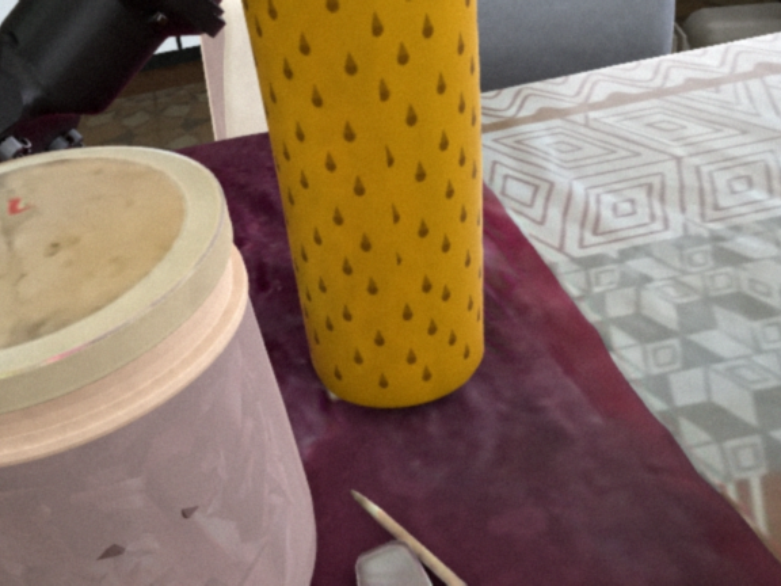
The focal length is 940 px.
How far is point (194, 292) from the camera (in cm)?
19.3
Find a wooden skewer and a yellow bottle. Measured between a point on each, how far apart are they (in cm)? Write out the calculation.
Wooden skewer: at (418, 551), depth: about 26.8 cm
Yellow bottle: at (399, 258), depth: about 28.9 cm
Offset across the image: about 8.4 cm
Depth offset = 28.9 - 26.8 = 2.1 cm
Distance = sqrt(offset across the image^2 + depth offset^2) = sqrt(8.4^2 + 2.1^2) = 8.7 cm
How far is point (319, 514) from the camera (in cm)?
29.0
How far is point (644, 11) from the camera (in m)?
0.631
